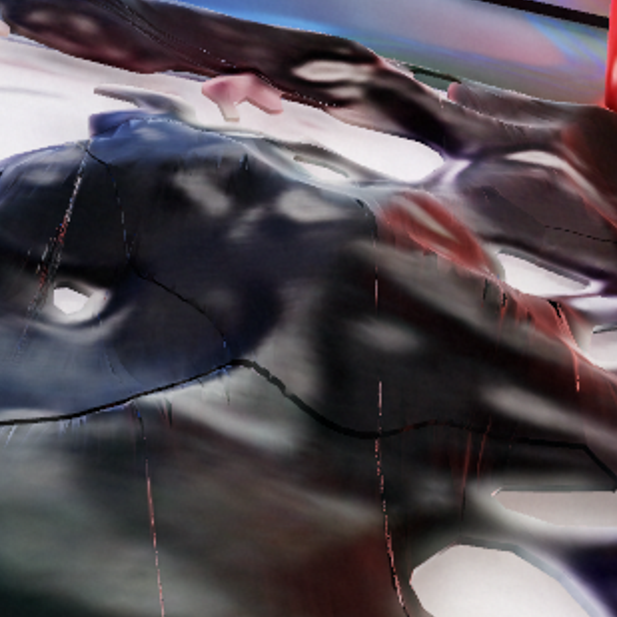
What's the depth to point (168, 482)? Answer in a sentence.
The distance from the camera to point (168, 482) is 6.3 cm.
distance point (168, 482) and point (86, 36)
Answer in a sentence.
A straight line from point (168, 482) to point (86, 36) would be 11.6 cm long.
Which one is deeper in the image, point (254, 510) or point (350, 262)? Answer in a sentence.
Of point (350, 262) and point (254, 510), the one sitting further away is point (350, 262).
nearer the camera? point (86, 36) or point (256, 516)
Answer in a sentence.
In the depth comparison of point (86, 36) and point (256, 516), the closer one is point (256, 516).
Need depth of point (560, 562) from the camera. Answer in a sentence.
In this image, the depth of point (560, 562) is roughly 8.6 cm.
